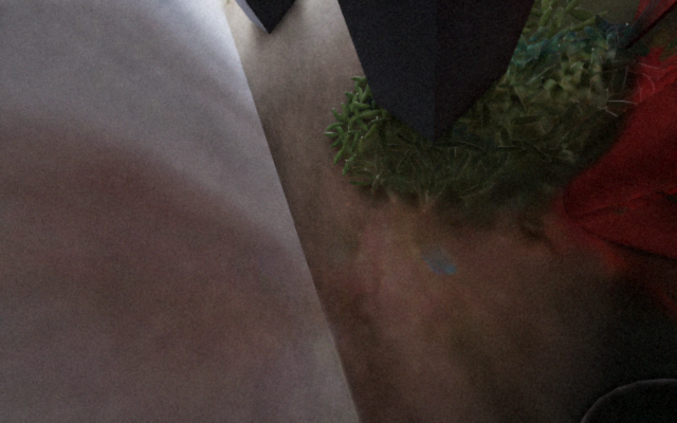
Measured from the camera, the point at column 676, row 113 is 7 inches away.
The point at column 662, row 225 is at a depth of 8 inches.
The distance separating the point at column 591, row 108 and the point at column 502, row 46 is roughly 6 inches.
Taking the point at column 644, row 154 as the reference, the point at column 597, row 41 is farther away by 3 inches.
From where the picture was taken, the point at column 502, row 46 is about 10 inches away.
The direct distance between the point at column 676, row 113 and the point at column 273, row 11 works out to 31 inches.
